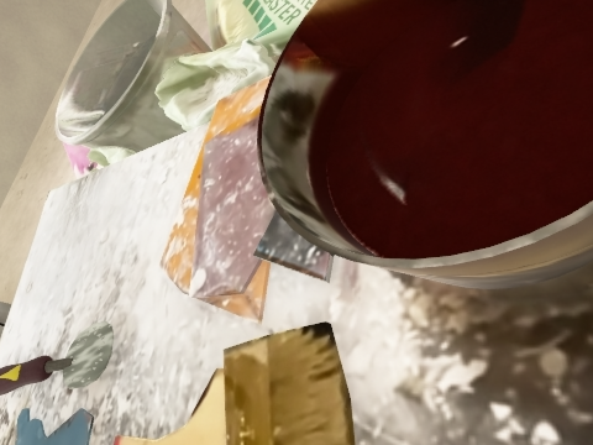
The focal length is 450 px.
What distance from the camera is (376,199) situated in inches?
8.73

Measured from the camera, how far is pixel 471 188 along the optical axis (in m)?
0.196

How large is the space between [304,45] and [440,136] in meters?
0.086

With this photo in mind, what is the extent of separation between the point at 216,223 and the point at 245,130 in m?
0.079

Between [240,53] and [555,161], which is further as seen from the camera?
[240,53]

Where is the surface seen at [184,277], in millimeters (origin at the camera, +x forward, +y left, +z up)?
(335, 86, -42)

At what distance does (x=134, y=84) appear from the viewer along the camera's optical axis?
1.109 meters

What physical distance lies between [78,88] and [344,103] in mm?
1484

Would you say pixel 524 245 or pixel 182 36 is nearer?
pixel 524 245

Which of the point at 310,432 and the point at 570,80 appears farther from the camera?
the point at 310,432

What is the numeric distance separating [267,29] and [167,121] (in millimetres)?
371

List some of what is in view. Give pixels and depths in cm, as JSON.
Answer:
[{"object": "scraper", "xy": [94, 357], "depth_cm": 35.6}]

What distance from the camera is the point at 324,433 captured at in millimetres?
218

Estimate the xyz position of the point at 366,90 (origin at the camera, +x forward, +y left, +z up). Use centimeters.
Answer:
(25.4, -3.9, 7.4)

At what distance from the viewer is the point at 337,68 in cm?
25.2

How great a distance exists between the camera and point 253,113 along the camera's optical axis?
1.162ft

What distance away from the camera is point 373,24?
24.7 cm

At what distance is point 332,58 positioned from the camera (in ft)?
0.814
